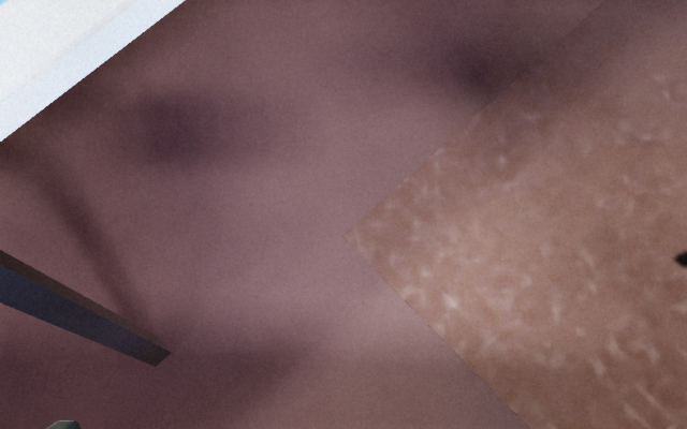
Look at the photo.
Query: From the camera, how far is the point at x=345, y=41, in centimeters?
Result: 119.1 cm.
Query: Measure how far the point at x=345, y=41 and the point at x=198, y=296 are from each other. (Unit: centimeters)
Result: 48.7 cm.
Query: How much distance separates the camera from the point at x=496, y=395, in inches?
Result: 39.1 in.
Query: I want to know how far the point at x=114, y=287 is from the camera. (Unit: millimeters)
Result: 1069 mm.
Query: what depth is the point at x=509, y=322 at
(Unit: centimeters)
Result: 102.4 cm.
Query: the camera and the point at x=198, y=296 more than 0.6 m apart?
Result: Yes.
